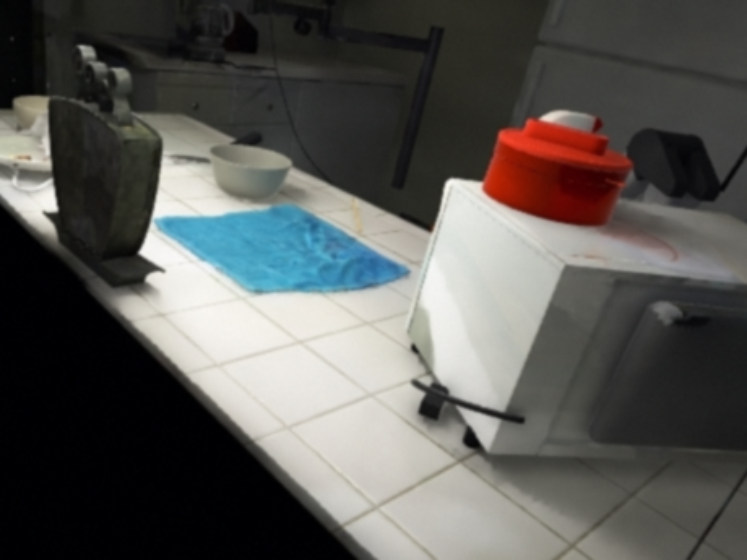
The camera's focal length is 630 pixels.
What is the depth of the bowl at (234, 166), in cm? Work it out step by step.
True size ≈ 13.0 cm
Opposite edges: (213, 172), (288, 172)
Size in pixels = 288 - 213 = 75 px
Depth = focal length · true size / size in pixels = 630 · 13.0 / 75 = 109.2 cm
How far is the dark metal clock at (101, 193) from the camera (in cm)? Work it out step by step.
True size ≈ 24.0 cm
Opposite edges: (99, 63), (104, 282)
Size in pixels = √((104 - 99)² + (282 - 63)²) = 219 px
Depth = focal length · true size / size in pixels = 630 · 24.0 / 219 = 69.0 cm
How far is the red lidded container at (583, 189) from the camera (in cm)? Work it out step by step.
True size ≈ 11.8 cm
Opposite edges: (487, 171), (616, 203)
Size in pixels = √((616 - 487)² + (203 - 171)²) = 133 px
Depth = focal length · true size / size in pixels = 630 · 11.8 / 133 = 55.9 cm
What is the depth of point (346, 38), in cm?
160.0
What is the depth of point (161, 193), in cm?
106.1
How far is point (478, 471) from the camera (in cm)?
55.6
